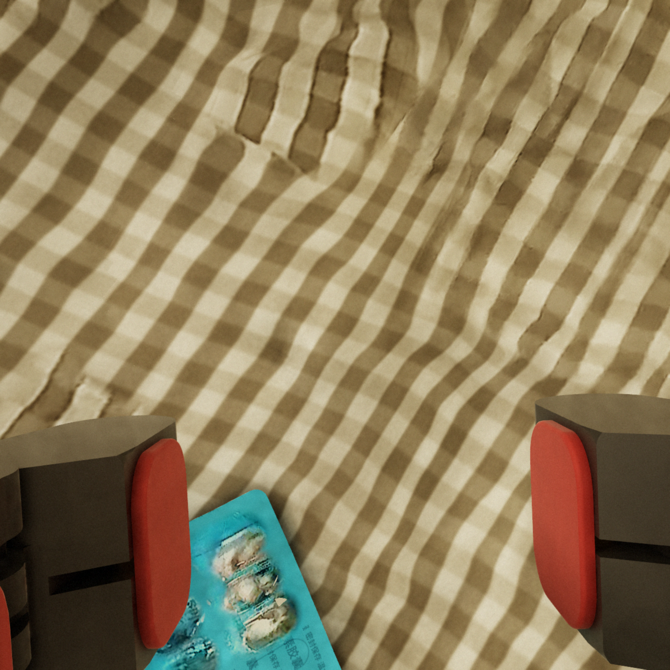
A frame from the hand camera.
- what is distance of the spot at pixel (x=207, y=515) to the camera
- 268 mm
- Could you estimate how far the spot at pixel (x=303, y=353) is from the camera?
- 273 mm
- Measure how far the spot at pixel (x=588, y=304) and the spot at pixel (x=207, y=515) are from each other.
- 155 mm
